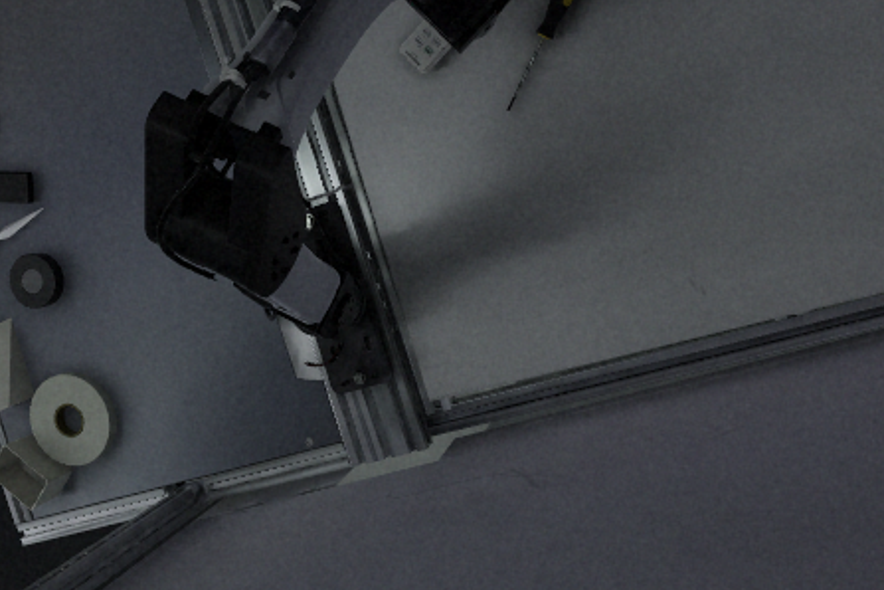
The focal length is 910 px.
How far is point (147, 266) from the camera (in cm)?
106.3
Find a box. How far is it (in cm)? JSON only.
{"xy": [30, 474], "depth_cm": 115.8}
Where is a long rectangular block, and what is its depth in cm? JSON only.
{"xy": [14, 181], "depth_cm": 109.3}
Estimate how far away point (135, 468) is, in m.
1.107
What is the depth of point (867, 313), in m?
0.853
